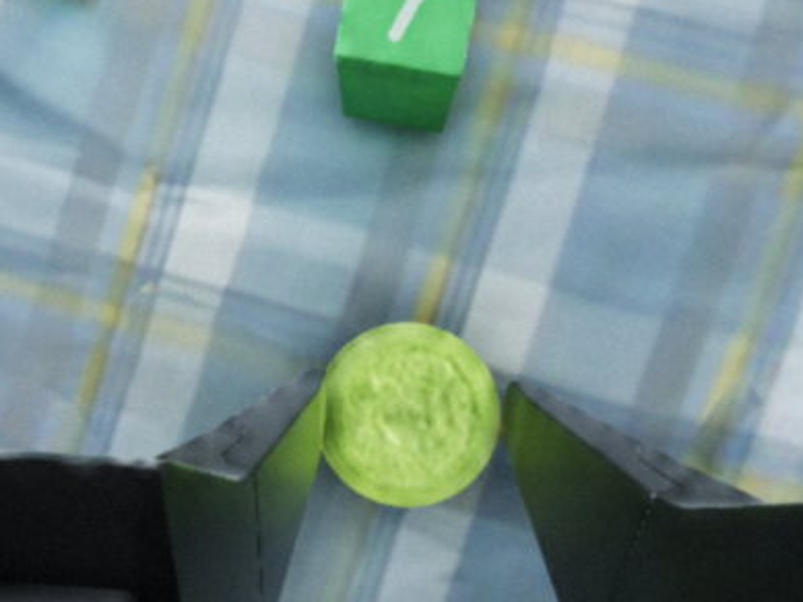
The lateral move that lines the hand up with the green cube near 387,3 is 0.3 in to the left.
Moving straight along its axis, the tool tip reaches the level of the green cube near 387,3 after 1.2 in.
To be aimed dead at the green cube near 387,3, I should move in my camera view up.
